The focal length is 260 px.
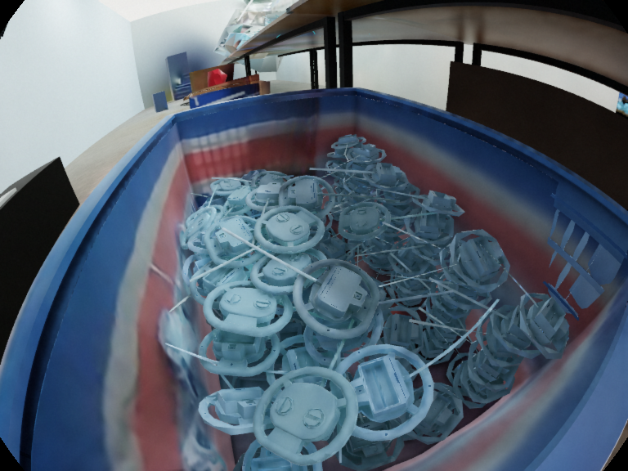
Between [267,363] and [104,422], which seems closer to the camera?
[104,422]

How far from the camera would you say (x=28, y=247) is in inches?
25.66

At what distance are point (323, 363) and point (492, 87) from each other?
850mm

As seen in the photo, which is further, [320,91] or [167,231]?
[320,91]

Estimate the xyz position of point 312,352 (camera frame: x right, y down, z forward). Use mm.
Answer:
(-1, 142, 289)

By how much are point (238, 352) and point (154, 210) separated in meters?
0.266

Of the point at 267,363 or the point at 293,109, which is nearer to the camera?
the point at 267,363

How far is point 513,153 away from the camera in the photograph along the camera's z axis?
11.94 inches

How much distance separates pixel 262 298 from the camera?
295 mm

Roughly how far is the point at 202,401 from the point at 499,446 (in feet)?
0.957

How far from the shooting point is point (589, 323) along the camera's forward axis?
7.75 inches

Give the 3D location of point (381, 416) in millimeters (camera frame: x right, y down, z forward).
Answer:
(61, 164, 187)

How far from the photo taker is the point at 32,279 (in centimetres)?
64.3

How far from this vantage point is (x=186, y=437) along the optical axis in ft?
0.692

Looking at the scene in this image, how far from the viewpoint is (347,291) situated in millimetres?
276

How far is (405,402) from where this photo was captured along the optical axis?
181 millimetres

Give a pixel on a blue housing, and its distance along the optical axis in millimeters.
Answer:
(363,222), 460 millimeters

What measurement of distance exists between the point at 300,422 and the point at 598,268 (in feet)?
1.350
